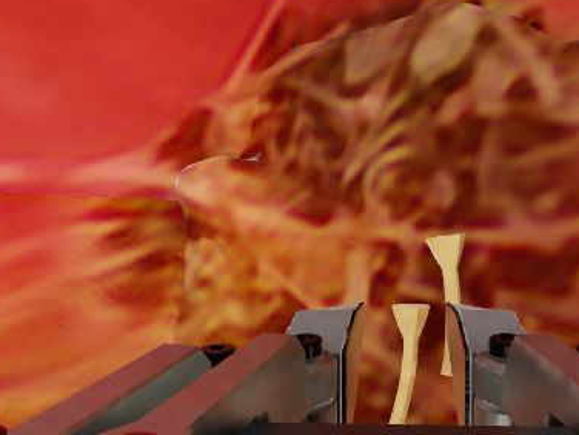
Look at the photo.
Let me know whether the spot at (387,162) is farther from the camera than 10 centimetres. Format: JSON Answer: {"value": true}
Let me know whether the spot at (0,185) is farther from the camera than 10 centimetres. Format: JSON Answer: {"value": true}
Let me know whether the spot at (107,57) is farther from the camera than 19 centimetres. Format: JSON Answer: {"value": true}
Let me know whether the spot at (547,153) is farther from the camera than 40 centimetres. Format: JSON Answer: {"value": false}
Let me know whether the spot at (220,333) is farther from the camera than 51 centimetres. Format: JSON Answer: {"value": false}
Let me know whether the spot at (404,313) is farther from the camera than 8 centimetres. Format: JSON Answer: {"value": true}
